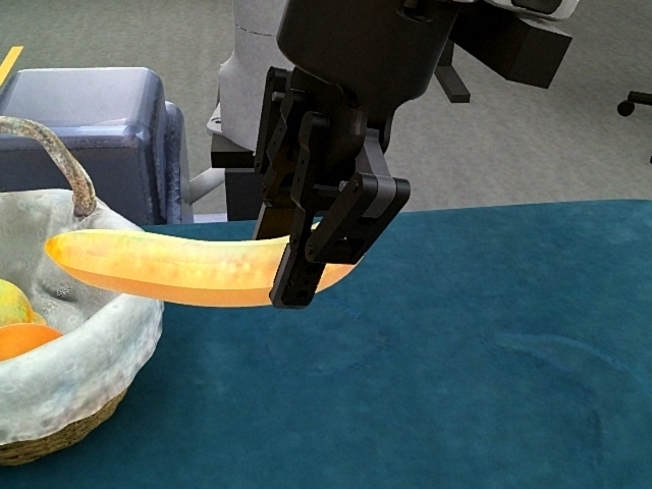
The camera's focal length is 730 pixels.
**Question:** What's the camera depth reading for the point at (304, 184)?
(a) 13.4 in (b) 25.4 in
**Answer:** a

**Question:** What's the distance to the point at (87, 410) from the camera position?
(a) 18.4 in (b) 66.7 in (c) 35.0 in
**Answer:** a

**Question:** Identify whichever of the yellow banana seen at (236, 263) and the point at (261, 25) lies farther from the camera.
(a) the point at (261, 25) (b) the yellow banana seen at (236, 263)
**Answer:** a

